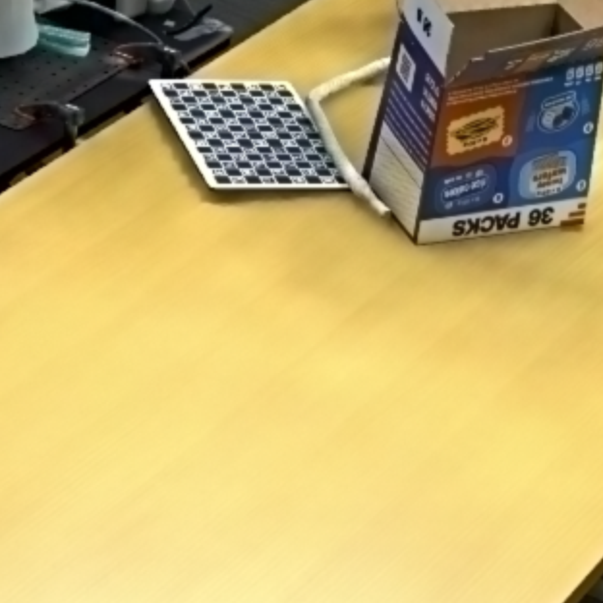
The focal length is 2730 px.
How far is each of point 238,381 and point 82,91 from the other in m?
0.722

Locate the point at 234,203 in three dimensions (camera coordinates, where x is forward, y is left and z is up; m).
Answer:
(3.376, 0.082, 0.121)

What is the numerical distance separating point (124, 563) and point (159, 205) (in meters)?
0.744

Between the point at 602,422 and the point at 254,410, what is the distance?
1.272 feet

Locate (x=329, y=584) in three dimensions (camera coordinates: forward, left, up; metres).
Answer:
(2.717, -0.028, -0.281)

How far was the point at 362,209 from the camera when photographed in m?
3.398

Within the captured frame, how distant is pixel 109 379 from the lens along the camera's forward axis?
2.997 m

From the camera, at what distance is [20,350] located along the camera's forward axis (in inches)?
119.24

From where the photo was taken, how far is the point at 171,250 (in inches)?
128.31

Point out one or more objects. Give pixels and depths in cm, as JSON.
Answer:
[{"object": "cardboard snack box", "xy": [526, 68], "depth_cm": 324.0}, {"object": "white flexible tube", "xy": [312, 99], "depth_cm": 359.4}]

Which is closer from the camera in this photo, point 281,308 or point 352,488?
point 352,488

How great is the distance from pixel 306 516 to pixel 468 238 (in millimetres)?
654

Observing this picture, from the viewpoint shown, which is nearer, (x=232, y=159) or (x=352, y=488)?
(x=352, y=488)

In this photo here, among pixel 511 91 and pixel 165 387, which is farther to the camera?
pixel 511 91

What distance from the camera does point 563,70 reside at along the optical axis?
328.2 centimetres

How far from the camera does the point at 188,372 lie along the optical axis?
3029 mm

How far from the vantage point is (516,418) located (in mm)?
3021

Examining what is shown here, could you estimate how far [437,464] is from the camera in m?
2.924
